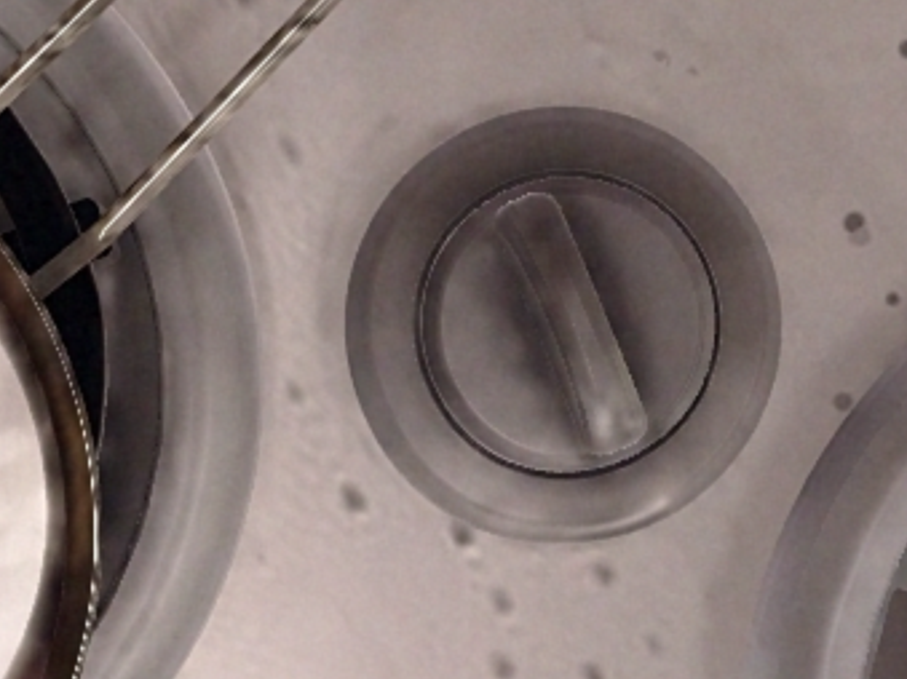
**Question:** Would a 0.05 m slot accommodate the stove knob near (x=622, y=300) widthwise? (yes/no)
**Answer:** yes

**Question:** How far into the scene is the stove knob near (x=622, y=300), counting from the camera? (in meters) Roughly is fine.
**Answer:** 0.23

